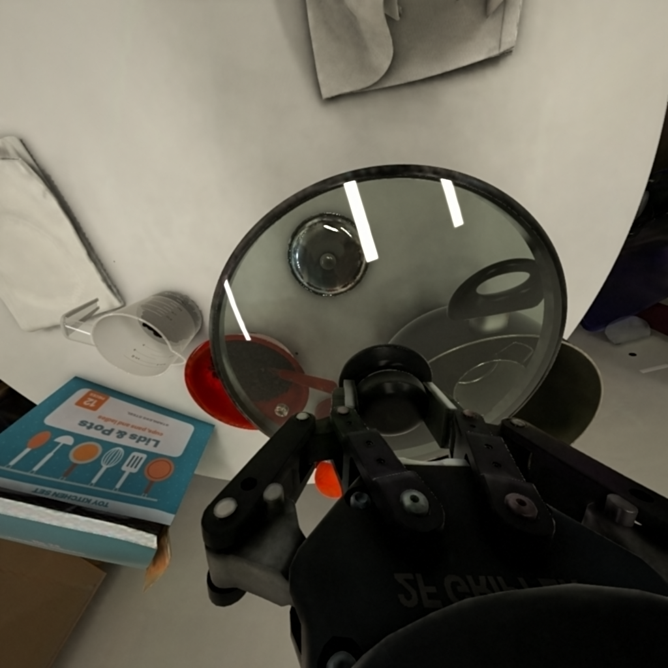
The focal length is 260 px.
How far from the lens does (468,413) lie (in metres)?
0.115

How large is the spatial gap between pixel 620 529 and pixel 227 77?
0.369 metres

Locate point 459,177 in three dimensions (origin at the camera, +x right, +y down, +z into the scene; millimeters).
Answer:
(62, -77, 125)

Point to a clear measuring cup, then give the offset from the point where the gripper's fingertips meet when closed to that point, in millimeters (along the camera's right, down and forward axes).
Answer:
(119, 338), offset (-286, -33, 136)

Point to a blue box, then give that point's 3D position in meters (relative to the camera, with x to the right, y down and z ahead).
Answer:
(90,468), at (-0.315, 0.174, 0.329)

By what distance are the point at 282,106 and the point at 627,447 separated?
2.968 feet

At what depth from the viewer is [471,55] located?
0.690ft

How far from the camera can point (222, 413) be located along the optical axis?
37.2 cm

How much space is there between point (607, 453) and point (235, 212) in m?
0.877

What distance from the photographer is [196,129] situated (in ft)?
0.814

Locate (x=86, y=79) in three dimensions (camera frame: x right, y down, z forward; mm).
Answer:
(-225, -231, 231)

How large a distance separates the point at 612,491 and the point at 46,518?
0.469 meters

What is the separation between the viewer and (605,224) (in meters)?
0.284

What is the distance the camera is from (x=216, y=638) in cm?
56.5

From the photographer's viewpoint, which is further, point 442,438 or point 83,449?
point 83,449

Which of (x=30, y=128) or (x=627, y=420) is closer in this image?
(x=30, y=128)

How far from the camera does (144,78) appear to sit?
23.0 centimetres

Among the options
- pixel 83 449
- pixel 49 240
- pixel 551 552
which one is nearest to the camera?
pixel 551 552

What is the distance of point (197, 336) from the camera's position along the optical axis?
36.6cm
